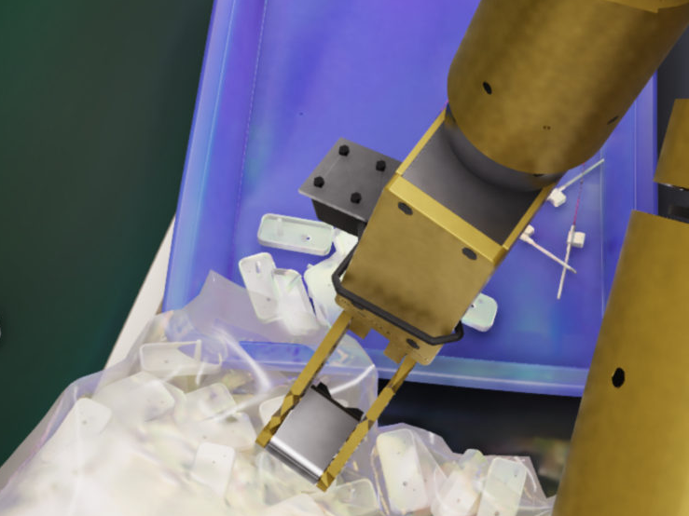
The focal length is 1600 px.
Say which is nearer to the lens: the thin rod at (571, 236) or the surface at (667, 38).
The surface at (667, 38)

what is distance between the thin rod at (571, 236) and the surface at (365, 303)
0.403 meters

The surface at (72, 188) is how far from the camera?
0.958 meters

